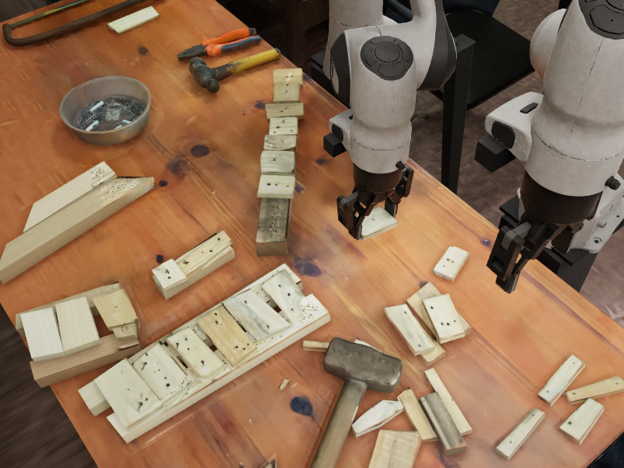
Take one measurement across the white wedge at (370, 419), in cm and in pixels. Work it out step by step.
True size ≈ 8.2 cm
Endpoints: (353, 431), (397, 401)
Apparent size = √((397 − 353)² + (431 − 401)²) = 53 px
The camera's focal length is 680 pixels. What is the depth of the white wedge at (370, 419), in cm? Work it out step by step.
Depth = focal length × true size / apparent size = 680 × 8.2 / 53 = 105.2 cm
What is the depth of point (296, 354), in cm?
107.3
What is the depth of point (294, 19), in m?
2.476
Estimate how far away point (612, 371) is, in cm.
105.9
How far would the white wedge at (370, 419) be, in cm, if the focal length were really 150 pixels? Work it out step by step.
Depth = focal length × true size / apparent size = 150 × 8.2 / 53 = 23.2 cm
